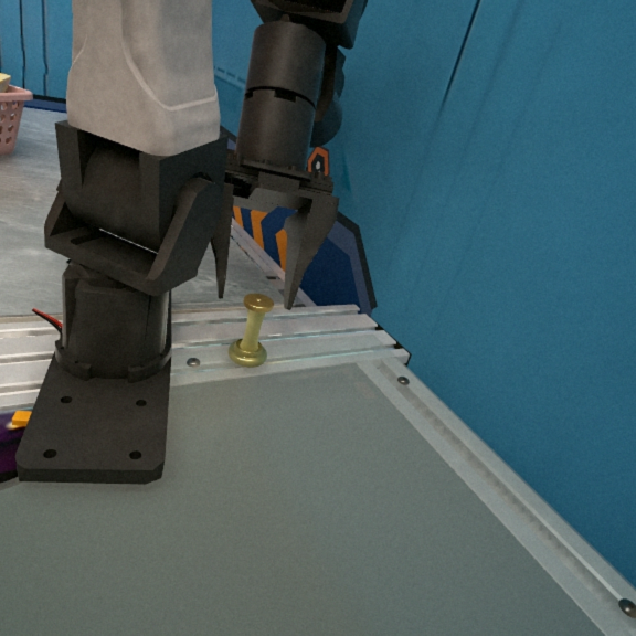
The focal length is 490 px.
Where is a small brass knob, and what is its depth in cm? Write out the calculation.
Pixel: (250, 354)
Edges: (243, 366), (265, 296)
Size in the image = √((265 - 243)² + (366 - 296)²) = 73 px
Physical size ≈ 5.3 cm
Depth = focal length · physical size / size in the image = 490 · 5.3 / 73 = 35.6 cm
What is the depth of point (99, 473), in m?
0.24
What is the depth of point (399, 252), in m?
0.44
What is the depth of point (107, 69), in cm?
22.6
